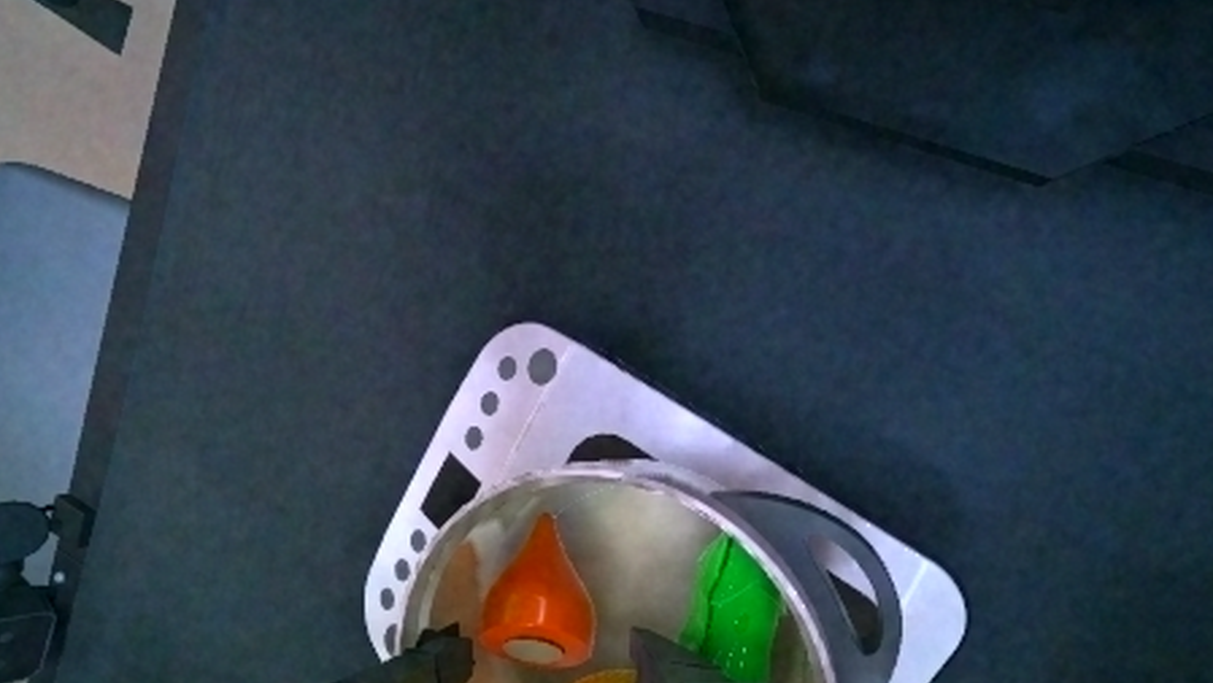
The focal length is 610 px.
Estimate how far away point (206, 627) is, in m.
0.318
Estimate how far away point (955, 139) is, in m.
0.172
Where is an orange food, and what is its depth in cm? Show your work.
Pixel: (514, 627)
Edges: (537, 521), (537, 666)
Apparent size = 666 − 521 = 145 px
Actual size ≈ 4.7 cm
Depth = focal length × actual size / apparent size = 610 × 4.7 / 145 = 19.8 cm
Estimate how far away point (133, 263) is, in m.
0.314
